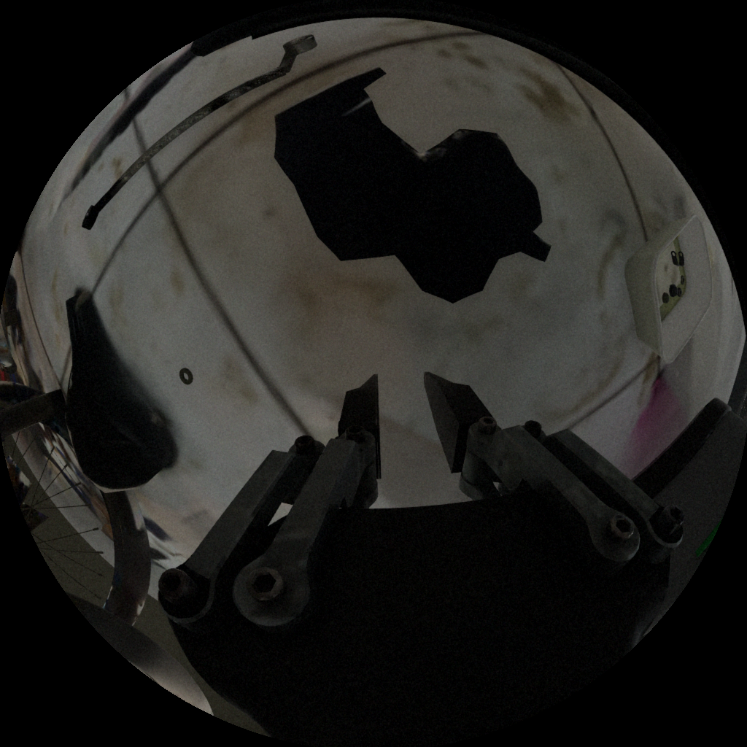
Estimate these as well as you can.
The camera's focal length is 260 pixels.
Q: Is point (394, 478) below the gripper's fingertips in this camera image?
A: yes
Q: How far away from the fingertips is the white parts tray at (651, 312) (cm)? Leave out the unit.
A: 26.6
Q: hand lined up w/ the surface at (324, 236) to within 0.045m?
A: no
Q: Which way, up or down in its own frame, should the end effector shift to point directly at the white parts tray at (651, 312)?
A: up
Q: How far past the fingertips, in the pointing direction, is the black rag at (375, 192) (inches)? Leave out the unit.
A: 2.4
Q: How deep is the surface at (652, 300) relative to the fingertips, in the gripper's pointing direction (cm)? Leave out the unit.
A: 3.0
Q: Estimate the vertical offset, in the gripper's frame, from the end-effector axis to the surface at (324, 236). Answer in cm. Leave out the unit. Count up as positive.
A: 8.0
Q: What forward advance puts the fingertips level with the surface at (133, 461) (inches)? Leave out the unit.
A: 1.0
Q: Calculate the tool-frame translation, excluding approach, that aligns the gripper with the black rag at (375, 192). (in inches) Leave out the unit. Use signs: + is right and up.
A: -0.5, 4.4
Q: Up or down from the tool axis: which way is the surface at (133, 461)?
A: down
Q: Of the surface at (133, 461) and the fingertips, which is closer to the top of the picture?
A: the fingertips
